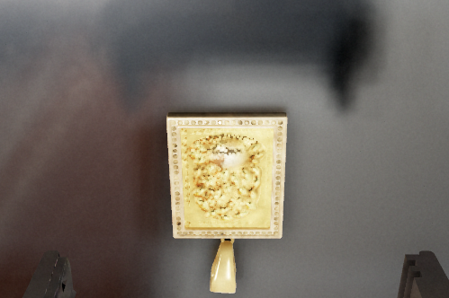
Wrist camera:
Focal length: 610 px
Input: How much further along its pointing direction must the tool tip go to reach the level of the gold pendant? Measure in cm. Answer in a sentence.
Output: Counting only the direction the gripper points, the gold pendant is ahead of the jaw tips by 5.1 cm.
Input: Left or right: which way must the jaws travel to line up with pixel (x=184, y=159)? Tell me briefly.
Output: Pixel (x=184, y=159) is positioned to the gripper's left.
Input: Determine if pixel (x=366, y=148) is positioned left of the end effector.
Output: No.
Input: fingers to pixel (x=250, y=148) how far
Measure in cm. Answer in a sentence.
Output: The gap between the jaw tips and pixel (x=250, y=148) is about 5.3 cm.
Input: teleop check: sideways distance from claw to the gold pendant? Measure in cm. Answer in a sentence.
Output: With respect to the gripper tips, the lateral displacement of the gold pendant is 0.8 cm left.
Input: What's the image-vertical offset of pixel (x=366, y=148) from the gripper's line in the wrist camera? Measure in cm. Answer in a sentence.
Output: For the arm to point straight at pixel (x=366, y=148), its up/down shift in the gripper's own frame is 0.5 cm up.
